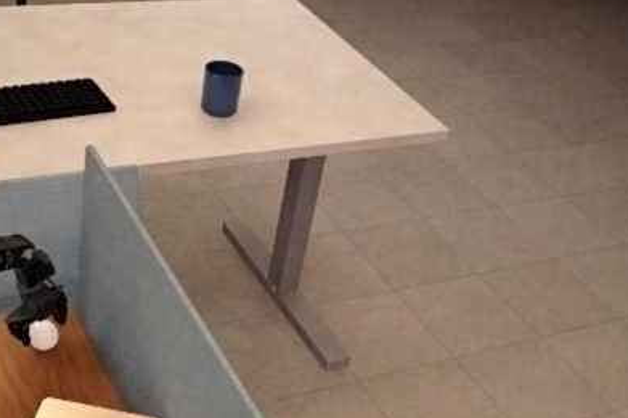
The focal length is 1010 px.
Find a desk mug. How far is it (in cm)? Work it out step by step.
Position in the image: (214, 89)
Endpoints: (218, 117), (225, 61)
Size in pixels = sqrt((225 - 218)**2 + (117 - 61)**2) = 56 px
True size ~ 12.1 cm
Depth = focal length * true size / size in pixels = 1010 * 12.1 / 56 = 218.2 cm
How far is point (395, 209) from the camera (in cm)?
328.8
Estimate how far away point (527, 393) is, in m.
2.626
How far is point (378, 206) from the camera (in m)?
3.287
